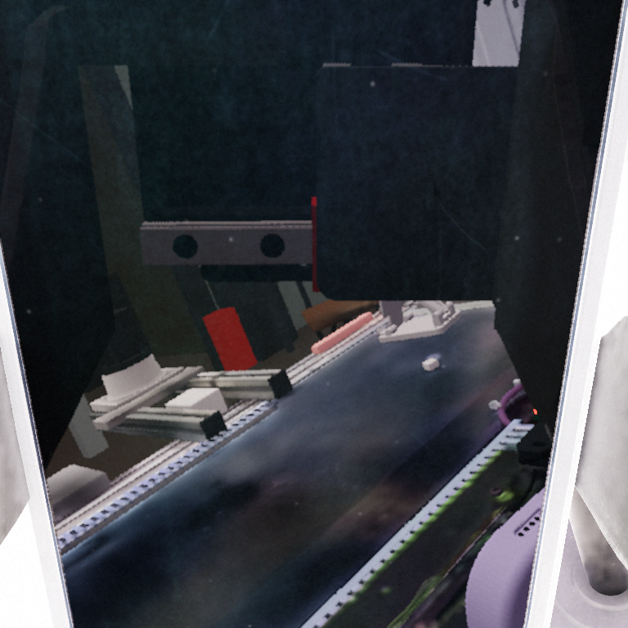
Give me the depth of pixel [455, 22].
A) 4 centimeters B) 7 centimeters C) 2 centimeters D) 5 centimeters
B
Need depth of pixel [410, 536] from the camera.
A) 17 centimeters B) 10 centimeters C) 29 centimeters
B
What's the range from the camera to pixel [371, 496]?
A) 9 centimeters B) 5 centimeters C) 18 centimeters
A
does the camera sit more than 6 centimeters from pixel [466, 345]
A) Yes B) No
A
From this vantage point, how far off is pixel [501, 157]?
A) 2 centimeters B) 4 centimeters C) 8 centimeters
C
